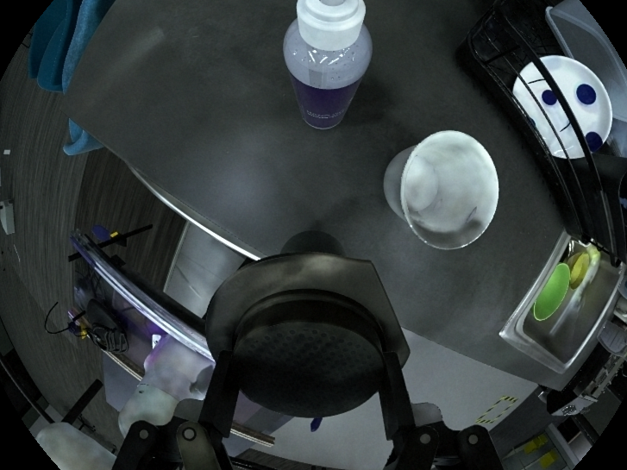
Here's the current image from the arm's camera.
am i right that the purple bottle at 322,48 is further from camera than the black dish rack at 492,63 no
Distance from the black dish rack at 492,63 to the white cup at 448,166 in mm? 181 mm
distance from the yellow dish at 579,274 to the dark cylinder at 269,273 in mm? 870 mm
